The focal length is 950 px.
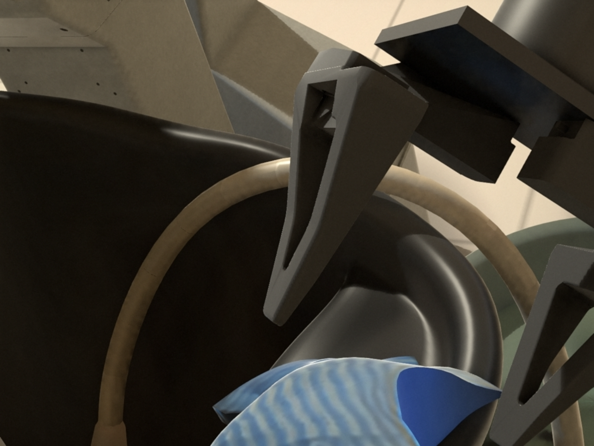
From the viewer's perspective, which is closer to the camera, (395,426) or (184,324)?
(395,426)

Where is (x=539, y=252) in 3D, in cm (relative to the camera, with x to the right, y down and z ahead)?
(33.9, 4.1, 132.8)

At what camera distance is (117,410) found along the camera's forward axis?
56.2 centimetres

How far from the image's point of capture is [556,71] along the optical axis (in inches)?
10.51

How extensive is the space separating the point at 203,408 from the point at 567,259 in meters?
0.337

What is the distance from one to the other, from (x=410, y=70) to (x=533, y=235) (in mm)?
1040

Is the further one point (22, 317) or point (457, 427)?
point (22, 317)

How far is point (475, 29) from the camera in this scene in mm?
259

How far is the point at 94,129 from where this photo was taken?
0.573m

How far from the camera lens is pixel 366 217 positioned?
0.464 meters

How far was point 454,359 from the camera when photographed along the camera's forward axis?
393mm

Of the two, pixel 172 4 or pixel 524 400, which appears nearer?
pixel 524 400

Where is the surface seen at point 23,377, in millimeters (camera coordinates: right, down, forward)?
(-180, 102, 626)

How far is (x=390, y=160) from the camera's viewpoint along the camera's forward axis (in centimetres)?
25.9

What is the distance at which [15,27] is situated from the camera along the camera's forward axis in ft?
3.186

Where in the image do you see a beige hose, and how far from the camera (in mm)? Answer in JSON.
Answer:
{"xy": [117, 356], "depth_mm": 551}

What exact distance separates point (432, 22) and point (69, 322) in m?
0.412

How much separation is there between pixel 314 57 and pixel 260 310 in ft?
2.764
